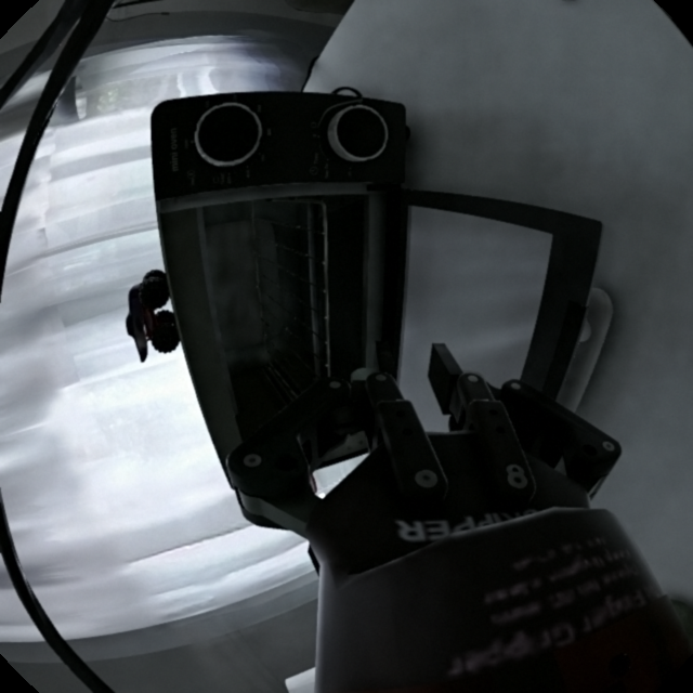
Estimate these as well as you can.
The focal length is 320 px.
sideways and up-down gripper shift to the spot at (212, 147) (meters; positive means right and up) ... [-0.113, 0.120]
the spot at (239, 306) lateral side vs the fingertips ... left
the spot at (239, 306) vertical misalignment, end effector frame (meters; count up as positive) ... -0.053
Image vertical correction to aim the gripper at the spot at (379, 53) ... up
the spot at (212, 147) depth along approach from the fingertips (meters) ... 0.033
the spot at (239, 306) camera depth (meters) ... 0.432
